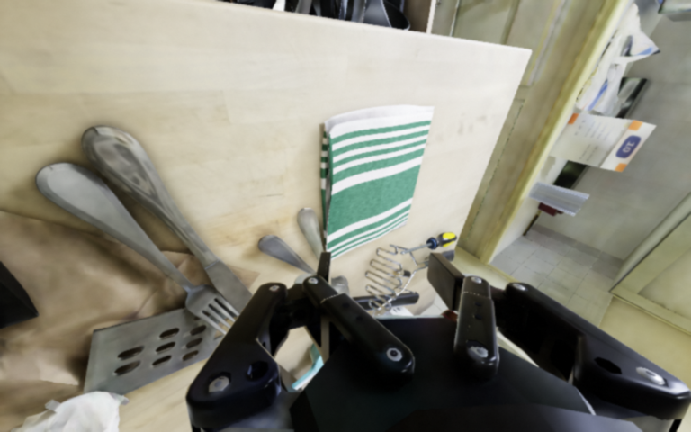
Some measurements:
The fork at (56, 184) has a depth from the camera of 12.5 cm.
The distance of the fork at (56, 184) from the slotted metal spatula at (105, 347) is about 12.6 cm.
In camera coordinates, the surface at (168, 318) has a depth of 19.7 cm.
